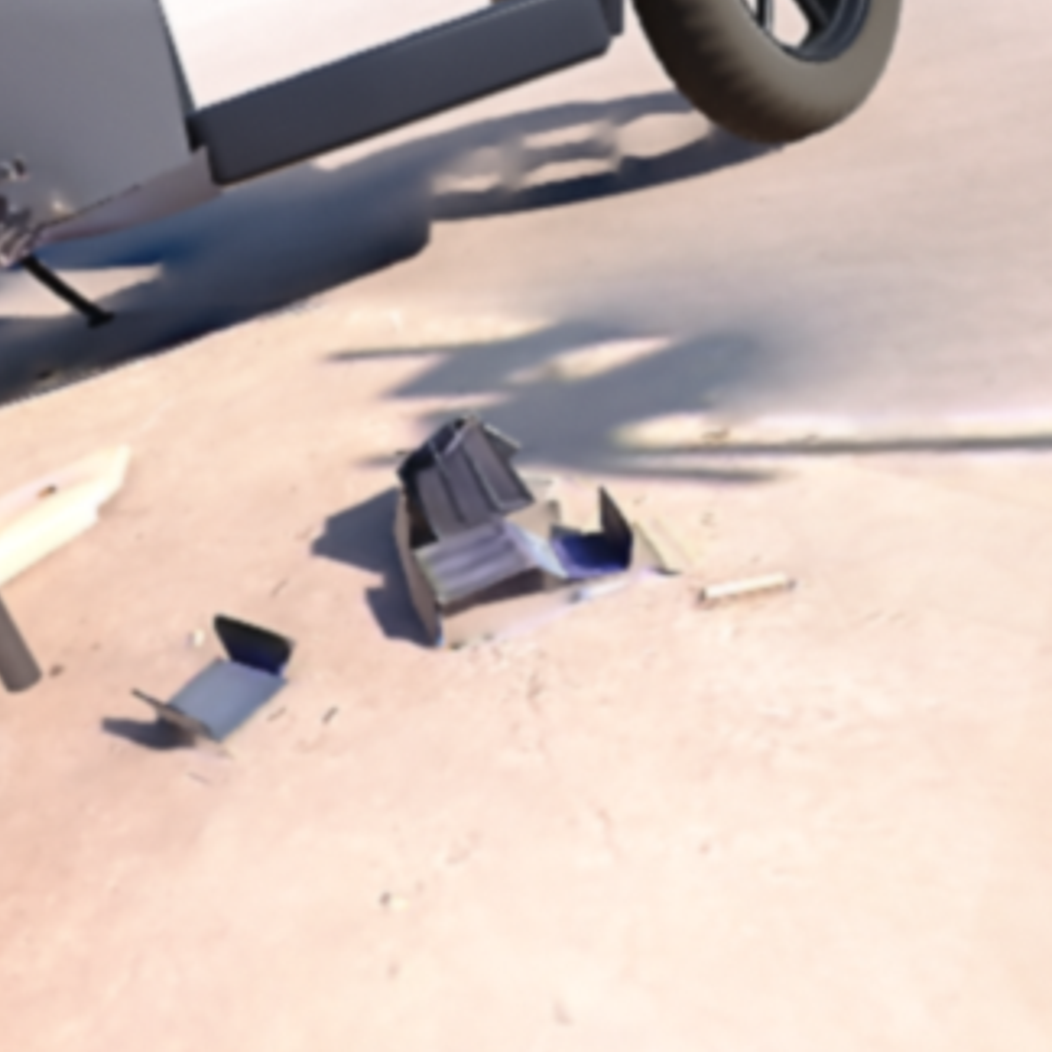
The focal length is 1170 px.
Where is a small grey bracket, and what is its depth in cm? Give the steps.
Location: (212, 712)
Edges: (172, 721), (272, 632)
Apparent size = sqrt((272 - 172)**2 + (721 - 632)**2) = 134 px
Actual size ~ 8.6 cm
Distance = focal length * actual size / apparent size = 1170 * 8.6 / 134 = 75.1 cm
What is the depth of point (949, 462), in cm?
74.5
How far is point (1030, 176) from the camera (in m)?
1.04
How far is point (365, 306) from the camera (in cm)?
126.1
